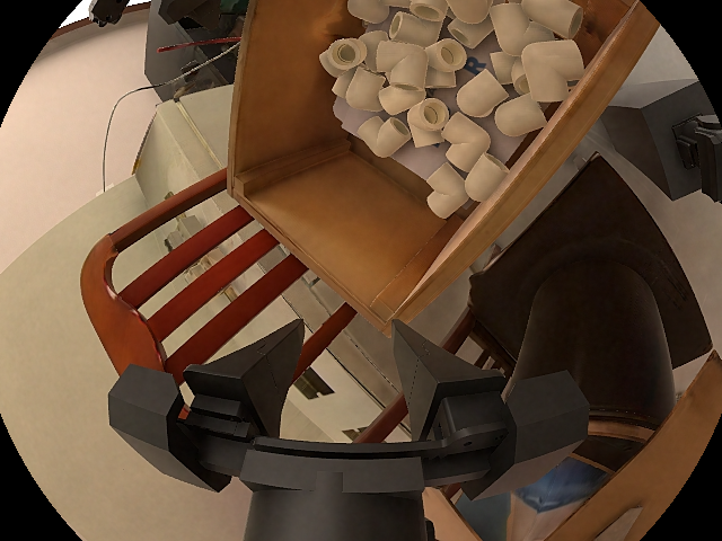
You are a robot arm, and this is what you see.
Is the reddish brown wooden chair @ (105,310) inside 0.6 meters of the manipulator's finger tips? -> yes
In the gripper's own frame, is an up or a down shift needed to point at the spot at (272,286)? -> down
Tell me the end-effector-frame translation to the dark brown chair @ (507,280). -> 0.285 meters to the right; 0.124 meters down; 0.274 meters forward
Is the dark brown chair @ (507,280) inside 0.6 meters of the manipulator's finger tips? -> yes
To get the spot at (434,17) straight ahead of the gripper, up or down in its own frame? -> up
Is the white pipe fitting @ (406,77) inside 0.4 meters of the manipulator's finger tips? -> yes
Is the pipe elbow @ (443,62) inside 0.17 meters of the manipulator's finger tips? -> no
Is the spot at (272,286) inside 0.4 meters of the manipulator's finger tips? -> yes
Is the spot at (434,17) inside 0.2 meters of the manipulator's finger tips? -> no
